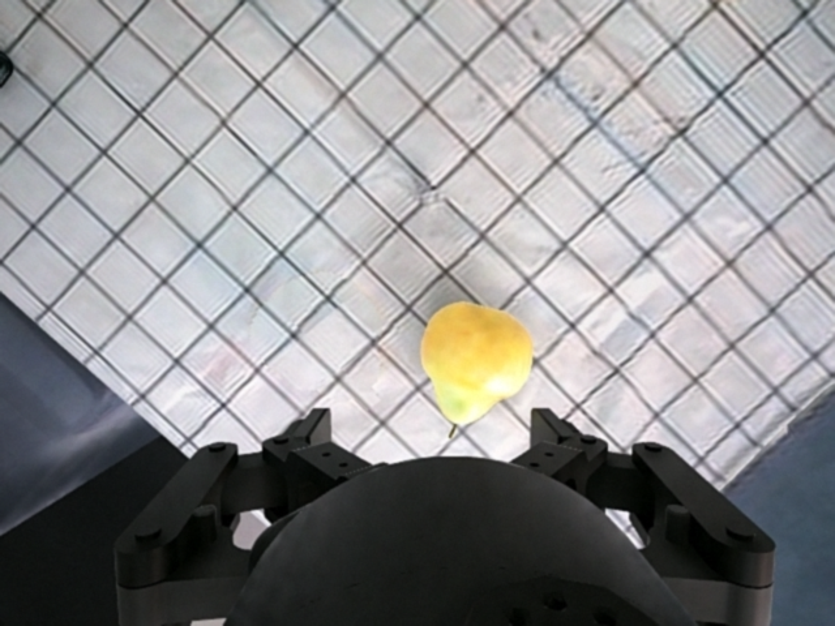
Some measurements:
<question>Determine the axial distance between the fingertips and the yellow fruit. In mm, please. Return JSON.</question>
<answer>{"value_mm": 73}</answer>
<question>Quick sanity check: is the surface at column 782, row 111 closer than 700 mm to the end effector tips? Return JSON.</question>
<answer>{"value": true}</answer>
<question>Is the gripper's aim off the yellow fruit by no more than 30 mm? Return JSON.</question>
<answer>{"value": false}</answer>
<question>To get the tool pointing straight at the surface at column 789, row 194, which way do I go and by how much, in mm? Return JSON. Use signs: + is right and up.</question>
<answer>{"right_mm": 268, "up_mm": 124}</answer>
<question>What direction, left or right, puts the gripper in line with the surface at column 542, row 154? Return JSON.</question>
<answer>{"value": "right"}</answer>
